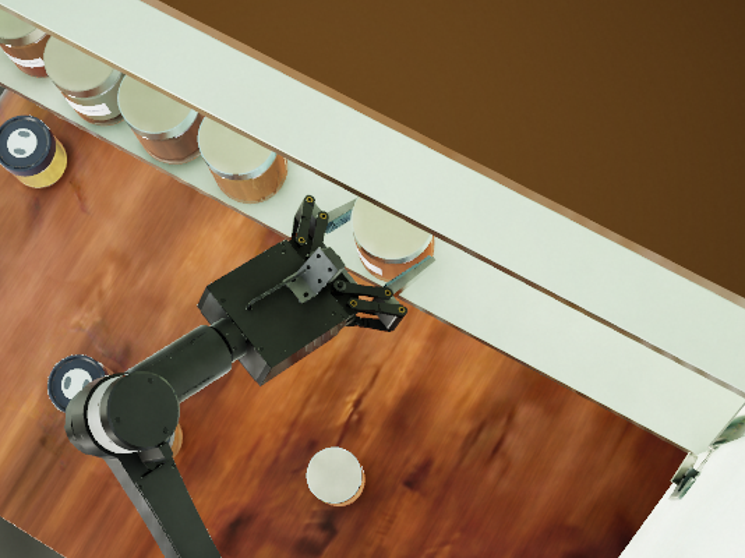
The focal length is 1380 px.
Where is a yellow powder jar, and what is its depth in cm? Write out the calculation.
Pixel: (42, 179)
Endpoints: (27, 185), (65, 150)
Apparent span = √((65 - 27)² + (185 - 150)²) = 52 px
Real span ≈ 8.0 cm
Distance from the camera = focal length × real span / apparent span = 1380 × 8.0 / 52 = 212.3 cm
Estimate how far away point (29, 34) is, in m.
1.343
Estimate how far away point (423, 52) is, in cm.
82.6
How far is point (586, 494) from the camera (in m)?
1.996
